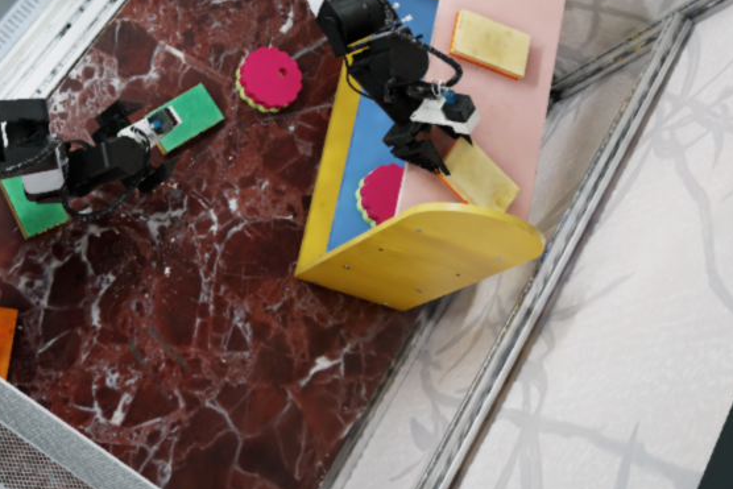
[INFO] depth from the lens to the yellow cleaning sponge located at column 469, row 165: 1.97 m
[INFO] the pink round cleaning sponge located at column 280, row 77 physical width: 0.10 m
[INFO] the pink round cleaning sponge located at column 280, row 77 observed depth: 2.34 m
